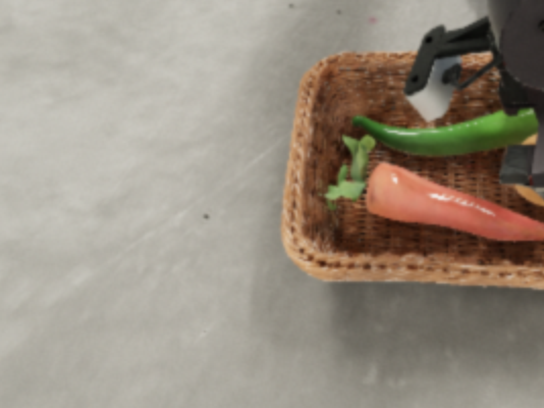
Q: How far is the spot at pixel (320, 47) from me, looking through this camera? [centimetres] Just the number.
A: 55.9
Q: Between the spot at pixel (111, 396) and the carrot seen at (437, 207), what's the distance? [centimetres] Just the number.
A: 28.5
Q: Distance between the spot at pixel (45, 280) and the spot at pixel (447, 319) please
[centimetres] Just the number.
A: 33.1
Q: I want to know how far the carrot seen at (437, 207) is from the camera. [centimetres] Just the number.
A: 42.1
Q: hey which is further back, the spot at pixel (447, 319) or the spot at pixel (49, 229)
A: spot at pixel (49, 229)
